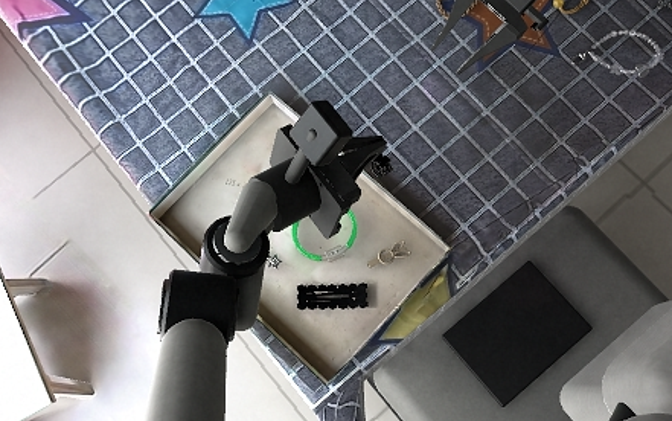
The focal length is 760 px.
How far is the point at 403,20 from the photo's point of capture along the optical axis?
3.196 feet

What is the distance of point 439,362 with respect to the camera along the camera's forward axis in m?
1.277

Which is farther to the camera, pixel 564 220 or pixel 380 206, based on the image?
pixel 564 220

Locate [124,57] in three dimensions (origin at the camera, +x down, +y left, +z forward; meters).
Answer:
(-0.203, 0.281, 0.995)

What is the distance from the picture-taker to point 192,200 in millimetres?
938

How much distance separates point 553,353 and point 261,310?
1.910 feet

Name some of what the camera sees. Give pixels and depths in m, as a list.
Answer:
- clear bead strand (613, 67): 0.935 m
- green plastic bangle (331, 257): 0.894 m

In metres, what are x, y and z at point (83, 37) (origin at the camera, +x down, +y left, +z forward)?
(-0.232, 0.340, 1.004)

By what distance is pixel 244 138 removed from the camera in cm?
95.2

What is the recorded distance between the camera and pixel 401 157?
0.937 meters

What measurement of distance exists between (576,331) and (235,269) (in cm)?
80.1

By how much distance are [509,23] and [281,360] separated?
455mm

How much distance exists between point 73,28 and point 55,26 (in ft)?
0.086

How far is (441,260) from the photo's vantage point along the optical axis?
0.866 meters

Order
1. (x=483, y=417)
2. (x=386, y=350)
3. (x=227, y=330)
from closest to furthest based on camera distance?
1. (x=227, y=330)
2. (x=386, y=350)
3. (x=483, y=417)

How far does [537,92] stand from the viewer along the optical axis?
940 millimetres

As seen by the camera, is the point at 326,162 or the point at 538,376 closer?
the point at 326,162

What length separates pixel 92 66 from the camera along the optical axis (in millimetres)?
994
